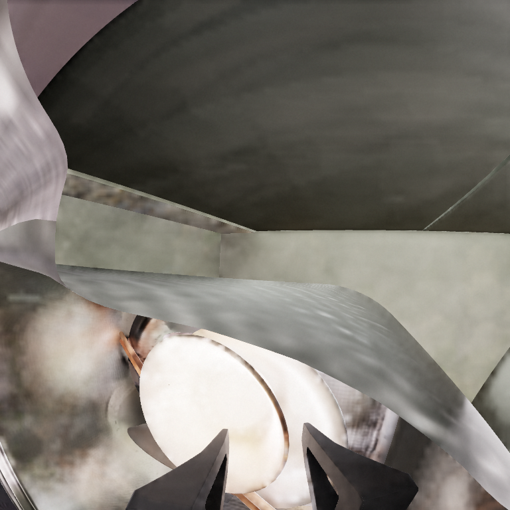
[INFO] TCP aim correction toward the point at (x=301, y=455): Right 28 mm, then down 49 mm
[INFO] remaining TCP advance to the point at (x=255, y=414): 45 mm
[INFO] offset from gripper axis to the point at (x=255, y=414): Left 6 mm, then down 20 mm
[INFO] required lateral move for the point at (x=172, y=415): Left
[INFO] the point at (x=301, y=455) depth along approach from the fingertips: 26 mm
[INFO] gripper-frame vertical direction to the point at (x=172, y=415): Down
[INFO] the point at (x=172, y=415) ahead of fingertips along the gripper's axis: 48 mm
